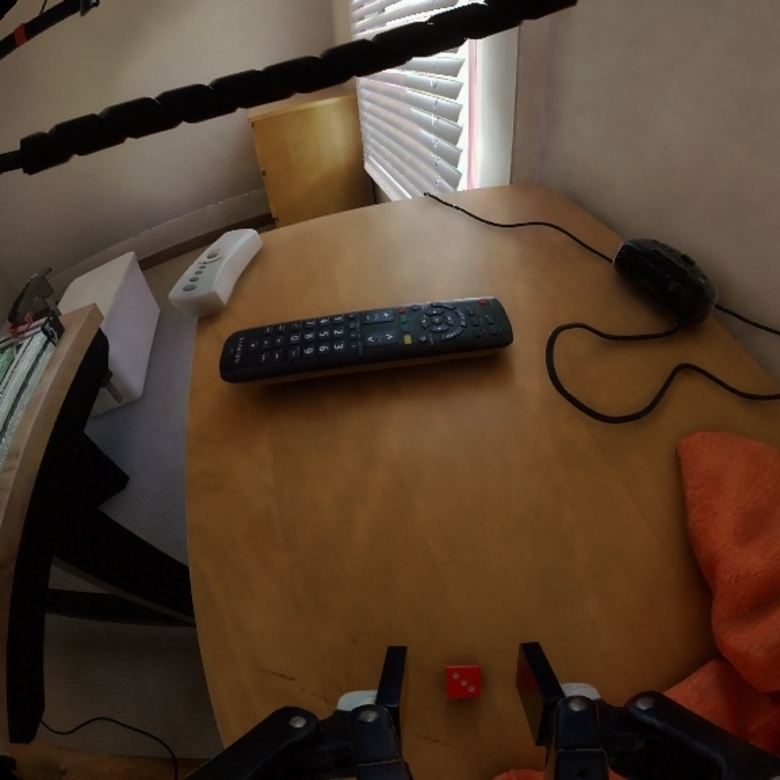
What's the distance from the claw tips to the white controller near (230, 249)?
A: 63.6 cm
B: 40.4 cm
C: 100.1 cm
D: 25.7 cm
B
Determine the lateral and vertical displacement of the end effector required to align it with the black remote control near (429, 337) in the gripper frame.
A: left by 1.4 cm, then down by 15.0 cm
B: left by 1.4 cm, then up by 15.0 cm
B
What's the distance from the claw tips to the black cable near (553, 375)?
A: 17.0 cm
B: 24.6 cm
A
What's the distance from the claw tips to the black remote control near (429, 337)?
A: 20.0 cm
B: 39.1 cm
A
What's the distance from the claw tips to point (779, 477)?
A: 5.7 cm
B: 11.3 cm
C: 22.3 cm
C
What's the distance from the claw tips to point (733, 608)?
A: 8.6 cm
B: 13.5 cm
B
